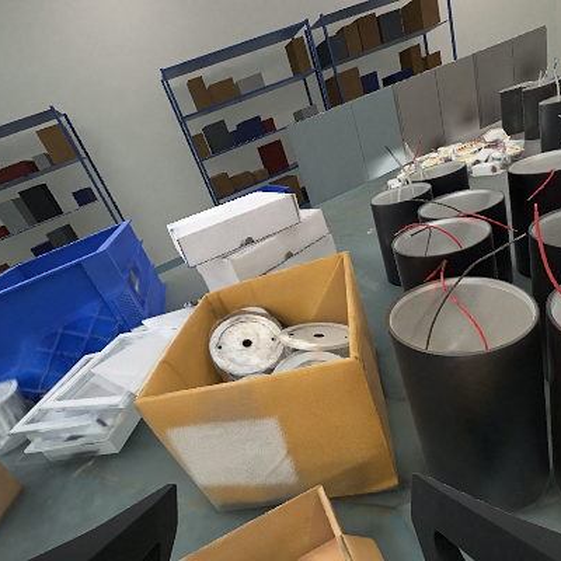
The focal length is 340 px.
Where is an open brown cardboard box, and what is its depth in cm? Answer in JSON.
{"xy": [300, 414], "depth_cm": 26.6}
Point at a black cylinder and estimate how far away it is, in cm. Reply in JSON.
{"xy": [457, 428], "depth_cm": 23.1}
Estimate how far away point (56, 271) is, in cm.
60.9
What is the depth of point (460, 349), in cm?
30.3
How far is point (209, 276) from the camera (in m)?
0.67
